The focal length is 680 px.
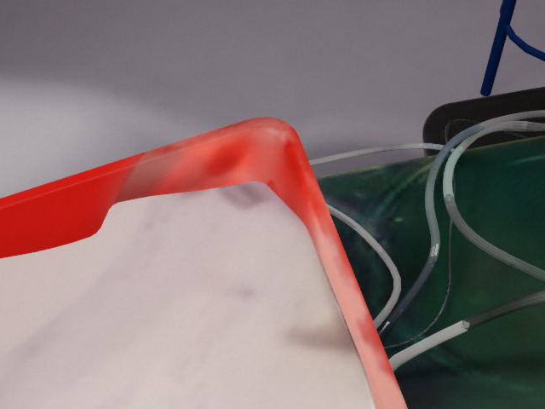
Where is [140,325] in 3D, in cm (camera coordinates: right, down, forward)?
(-5.8, 5.3, 30.0)

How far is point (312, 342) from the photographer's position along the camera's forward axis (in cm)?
28.3

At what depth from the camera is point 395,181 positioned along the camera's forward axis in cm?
44.8

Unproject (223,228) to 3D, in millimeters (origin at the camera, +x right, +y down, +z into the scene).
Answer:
(-23, 12, 327)

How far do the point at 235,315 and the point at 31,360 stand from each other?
0.090m

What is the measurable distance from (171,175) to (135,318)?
0.300ft

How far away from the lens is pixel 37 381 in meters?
0.290

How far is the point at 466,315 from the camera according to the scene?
0.379 m

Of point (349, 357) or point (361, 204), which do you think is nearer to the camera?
point (349, 357)

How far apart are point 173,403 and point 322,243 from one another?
0.094 meters

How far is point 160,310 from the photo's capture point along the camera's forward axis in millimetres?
303

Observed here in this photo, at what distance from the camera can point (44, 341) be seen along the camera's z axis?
0.989 feet

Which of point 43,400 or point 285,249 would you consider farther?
point 285,249

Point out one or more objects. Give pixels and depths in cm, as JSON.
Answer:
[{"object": "thin curved tube", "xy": [458, 328], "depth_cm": 32.5}]

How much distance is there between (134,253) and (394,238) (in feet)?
0.557

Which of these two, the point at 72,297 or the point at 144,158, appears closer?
the point at 72,297

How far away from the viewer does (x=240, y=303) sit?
30.0 cm

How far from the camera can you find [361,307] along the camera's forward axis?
0.285m
